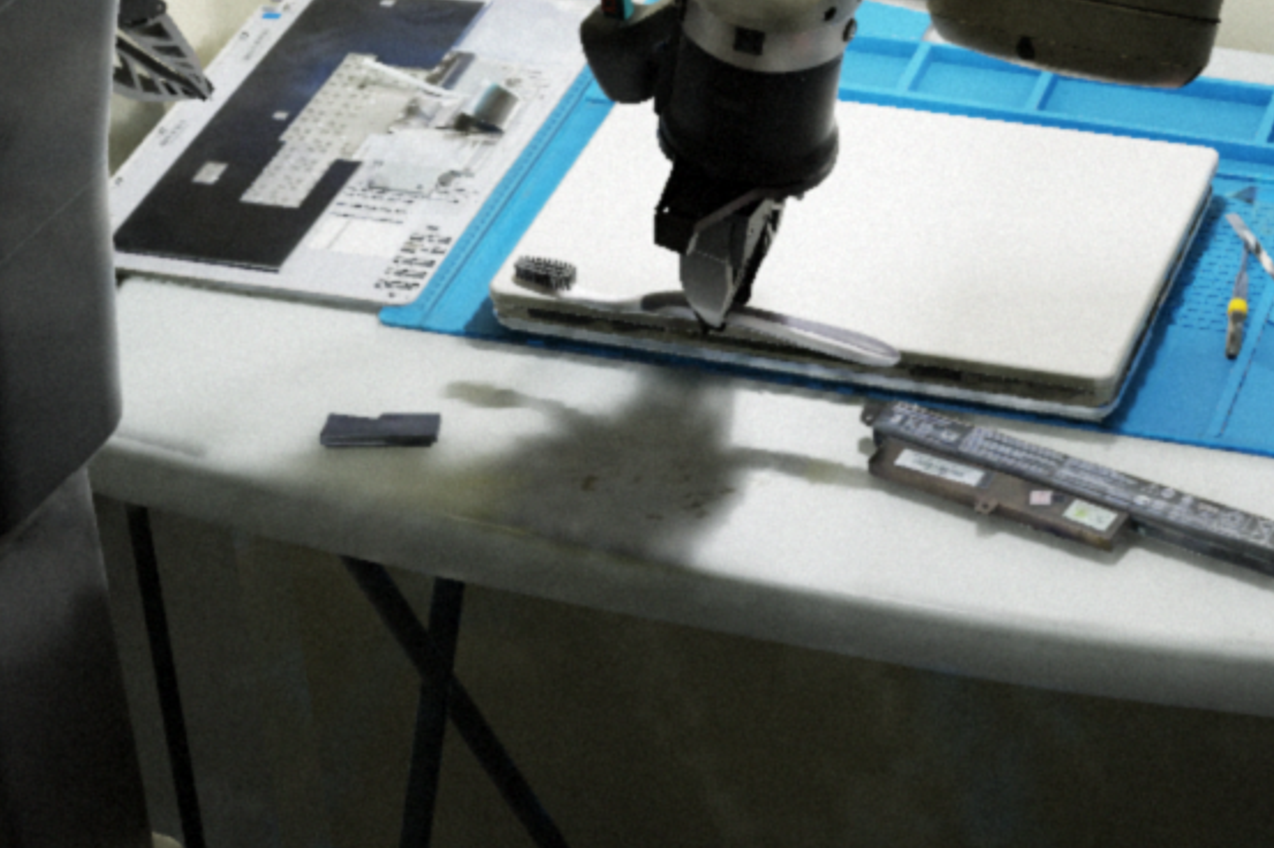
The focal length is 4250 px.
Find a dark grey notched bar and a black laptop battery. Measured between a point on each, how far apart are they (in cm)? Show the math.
Dark grey notched bar: pixel (344, 425), depth: about 197.5 cm
Black laptop battery: pixel (1093, 503), depth: about 186.4 cm
Offset across the image: about 33.6 cm
Depth offset = 197.5 - 186.4 = 11.1 cm
Distance = sqrt(offset across the image^2 + depth offset^2) = sqrt(33.6^2 + 11.1^2) = 35.4 cm
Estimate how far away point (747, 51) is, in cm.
178.9
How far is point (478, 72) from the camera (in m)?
2.225
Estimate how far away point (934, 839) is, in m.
2.593
